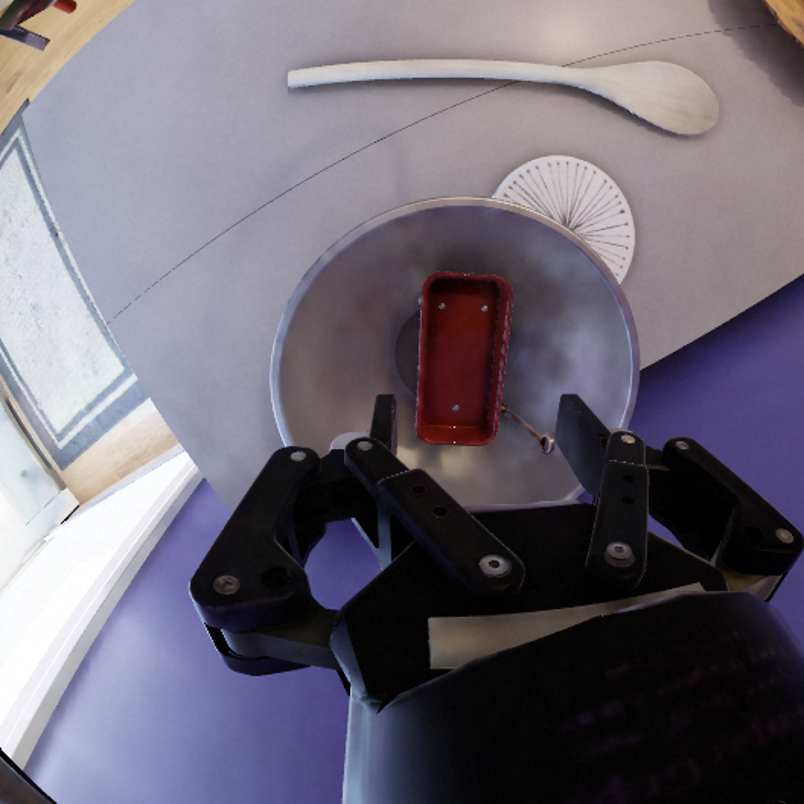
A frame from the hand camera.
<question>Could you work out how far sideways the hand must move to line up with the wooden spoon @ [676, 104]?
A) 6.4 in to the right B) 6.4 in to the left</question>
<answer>A) 6.4 in to the right</answer>
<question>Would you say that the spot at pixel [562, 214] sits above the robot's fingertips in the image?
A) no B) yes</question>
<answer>B) yes</answer>
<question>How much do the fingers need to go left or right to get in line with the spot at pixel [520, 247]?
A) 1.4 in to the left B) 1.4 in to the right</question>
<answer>B) 1.4 in to the right</answer>
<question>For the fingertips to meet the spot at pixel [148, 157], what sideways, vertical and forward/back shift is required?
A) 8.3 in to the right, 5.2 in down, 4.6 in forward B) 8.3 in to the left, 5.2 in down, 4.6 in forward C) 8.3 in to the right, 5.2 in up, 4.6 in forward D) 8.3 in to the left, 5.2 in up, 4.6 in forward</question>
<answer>D) 8.3 in to the left, 5.2 in up, 4.6 in forward</answer>
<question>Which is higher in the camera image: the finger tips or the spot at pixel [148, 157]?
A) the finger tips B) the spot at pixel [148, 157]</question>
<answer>B) the spot at pixel [148, 157]</answer>
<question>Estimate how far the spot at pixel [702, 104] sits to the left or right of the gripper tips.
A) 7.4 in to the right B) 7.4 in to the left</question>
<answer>A) 7.4 in to the right</answer>
